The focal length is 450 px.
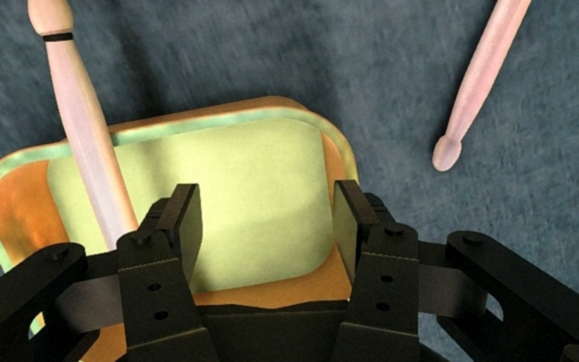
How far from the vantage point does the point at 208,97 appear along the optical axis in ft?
0.775

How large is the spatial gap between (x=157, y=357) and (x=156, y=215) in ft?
0.252

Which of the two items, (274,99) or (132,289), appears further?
(274,99)

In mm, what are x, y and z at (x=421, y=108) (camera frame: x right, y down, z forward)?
(72, -40, 246)

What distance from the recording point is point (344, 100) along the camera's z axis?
242 millimetres

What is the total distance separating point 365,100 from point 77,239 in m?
0.180

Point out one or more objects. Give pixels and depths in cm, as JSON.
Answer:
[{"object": "wooden stick", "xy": [470, 100], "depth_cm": 23.3}]

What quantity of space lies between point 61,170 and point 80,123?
0.086m

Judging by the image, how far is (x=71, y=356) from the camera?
0.103 metres

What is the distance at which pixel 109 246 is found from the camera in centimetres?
19.1

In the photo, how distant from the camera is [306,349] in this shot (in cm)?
7.7

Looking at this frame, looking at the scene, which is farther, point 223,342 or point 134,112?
point 134,112

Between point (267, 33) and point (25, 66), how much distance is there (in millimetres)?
122

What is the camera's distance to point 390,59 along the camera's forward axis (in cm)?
23.6

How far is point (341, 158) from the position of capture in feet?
0.653

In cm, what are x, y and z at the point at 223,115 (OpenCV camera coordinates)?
(-2.7, -2.7, 18.7)

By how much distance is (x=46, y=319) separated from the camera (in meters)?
0.106

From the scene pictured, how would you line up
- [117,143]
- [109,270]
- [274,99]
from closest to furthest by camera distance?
[109,270] → [117,143] → [274,99]
